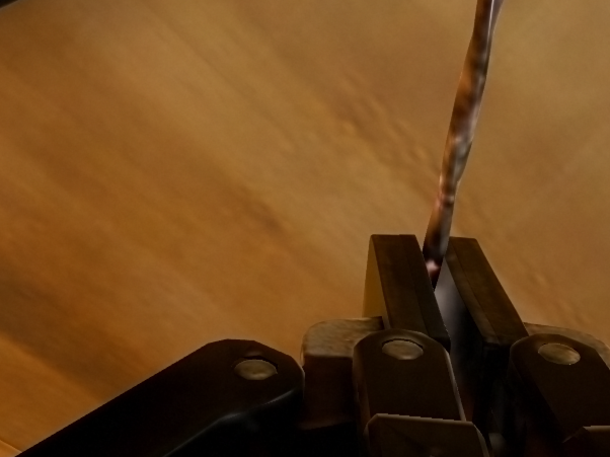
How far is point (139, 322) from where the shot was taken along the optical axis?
0.925 feet

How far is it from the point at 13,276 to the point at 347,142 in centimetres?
9.5

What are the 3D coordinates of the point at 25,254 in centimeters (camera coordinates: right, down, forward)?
(-7.1, 0.7, 26.1)

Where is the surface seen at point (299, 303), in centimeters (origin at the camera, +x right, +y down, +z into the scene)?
(-0.2, 2.0, 27.9)

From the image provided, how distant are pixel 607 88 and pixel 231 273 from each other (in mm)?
102

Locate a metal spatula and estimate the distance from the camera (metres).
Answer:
[452, 162], 0.147 metres

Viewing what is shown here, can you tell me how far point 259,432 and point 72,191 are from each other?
0.141m

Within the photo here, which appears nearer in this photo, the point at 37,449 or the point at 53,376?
the point at 37,449

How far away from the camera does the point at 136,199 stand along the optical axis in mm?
248

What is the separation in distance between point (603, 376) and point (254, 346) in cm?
4.1

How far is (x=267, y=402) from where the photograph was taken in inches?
4.51

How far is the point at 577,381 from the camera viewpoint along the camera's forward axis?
0.401 ft

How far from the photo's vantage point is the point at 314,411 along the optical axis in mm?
123

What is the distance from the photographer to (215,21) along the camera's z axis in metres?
0.213

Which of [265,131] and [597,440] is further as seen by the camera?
[265,131]

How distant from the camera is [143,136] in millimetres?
234

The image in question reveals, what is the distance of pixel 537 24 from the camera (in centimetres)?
21.8

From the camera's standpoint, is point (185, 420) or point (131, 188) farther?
point (131, 188)
